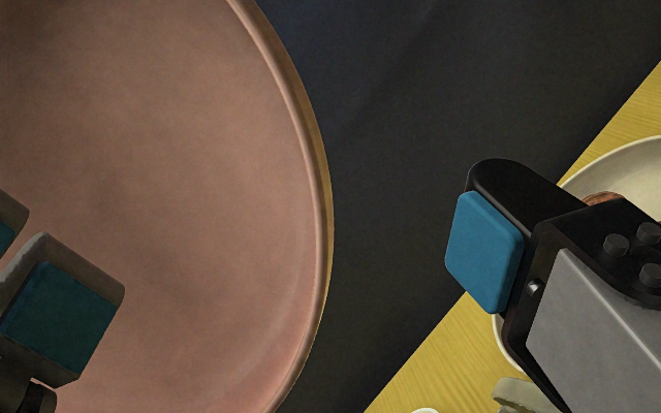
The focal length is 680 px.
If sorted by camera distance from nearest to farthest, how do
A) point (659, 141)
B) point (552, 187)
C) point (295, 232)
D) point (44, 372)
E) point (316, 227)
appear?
point (552, 187) → point (44, 372) → point (316, 227) → point (295, 232) → point (659, 141)

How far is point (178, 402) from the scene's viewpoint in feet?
0.844

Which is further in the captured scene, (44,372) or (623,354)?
(44,372)

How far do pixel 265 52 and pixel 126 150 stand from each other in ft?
0.263

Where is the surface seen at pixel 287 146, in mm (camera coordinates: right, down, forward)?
(-13, -19, 210)

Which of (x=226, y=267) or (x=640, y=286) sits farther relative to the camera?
(x=226, y=267)

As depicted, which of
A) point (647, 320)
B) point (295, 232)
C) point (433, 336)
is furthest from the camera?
point (433, 336)

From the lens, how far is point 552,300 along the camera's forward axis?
12.7 centimetres

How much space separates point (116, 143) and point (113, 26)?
0.039 m

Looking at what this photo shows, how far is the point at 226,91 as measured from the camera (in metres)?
0.213

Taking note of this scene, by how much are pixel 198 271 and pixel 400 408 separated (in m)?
0.446

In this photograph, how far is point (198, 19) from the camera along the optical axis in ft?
0.680

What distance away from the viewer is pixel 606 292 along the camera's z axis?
11.4cm

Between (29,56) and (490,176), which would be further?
(29,56)

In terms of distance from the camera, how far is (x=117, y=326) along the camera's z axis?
0.849 ft

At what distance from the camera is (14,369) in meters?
0.158

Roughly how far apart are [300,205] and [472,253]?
84mm

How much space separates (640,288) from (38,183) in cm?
20.9

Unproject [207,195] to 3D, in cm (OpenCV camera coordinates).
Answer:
(-4.1, -0.4, 22.8)

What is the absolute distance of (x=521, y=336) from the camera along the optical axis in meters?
0.144

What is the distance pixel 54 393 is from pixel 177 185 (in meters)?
0.084

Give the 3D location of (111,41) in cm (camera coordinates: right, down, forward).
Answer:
(-7.1, -5.3, 22.0)

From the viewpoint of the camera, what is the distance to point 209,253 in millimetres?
235
